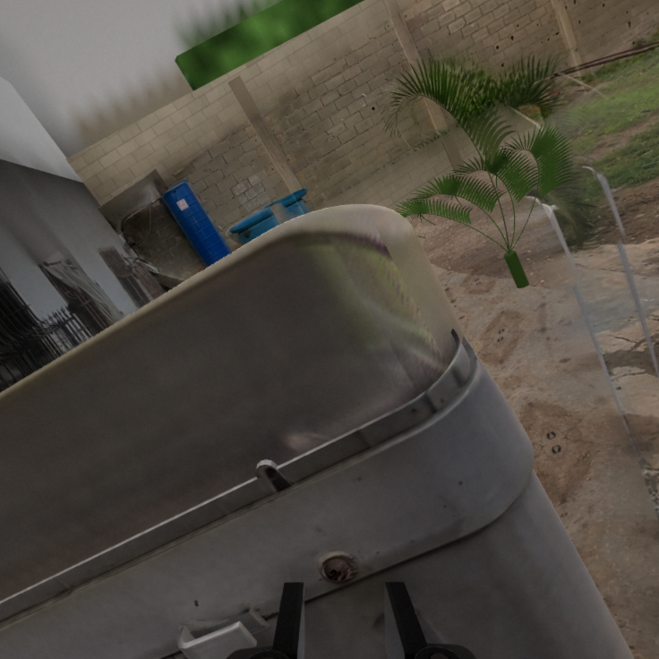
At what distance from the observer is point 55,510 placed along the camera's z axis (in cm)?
16.9

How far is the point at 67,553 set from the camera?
17.9 centimetres

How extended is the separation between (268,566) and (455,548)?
0.065 metres

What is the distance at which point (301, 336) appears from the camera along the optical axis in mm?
142

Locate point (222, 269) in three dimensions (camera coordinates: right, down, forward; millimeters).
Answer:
(-31, -17, 133)

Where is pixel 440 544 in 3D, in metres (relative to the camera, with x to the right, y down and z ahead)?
(0.038, 0.073, 0.152)

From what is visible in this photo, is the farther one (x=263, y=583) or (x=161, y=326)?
(x=263, y=583)

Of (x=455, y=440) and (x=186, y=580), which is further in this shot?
(x=186, y=580)

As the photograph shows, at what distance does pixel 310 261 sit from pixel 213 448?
76 mm

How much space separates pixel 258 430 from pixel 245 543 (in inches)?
1.55

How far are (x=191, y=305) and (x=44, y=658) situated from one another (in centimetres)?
16.1

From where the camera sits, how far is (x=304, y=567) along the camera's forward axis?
158 millimetres

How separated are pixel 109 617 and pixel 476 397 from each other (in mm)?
159

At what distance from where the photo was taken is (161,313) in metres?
0.138

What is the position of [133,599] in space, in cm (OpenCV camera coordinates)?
(-7.3, 10.0, 16.6)

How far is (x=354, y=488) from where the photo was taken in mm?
147

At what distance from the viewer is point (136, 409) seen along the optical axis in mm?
152

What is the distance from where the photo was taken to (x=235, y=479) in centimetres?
16.5

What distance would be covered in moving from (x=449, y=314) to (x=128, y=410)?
0.118m

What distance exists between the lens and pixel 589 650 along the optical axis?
0.183 m
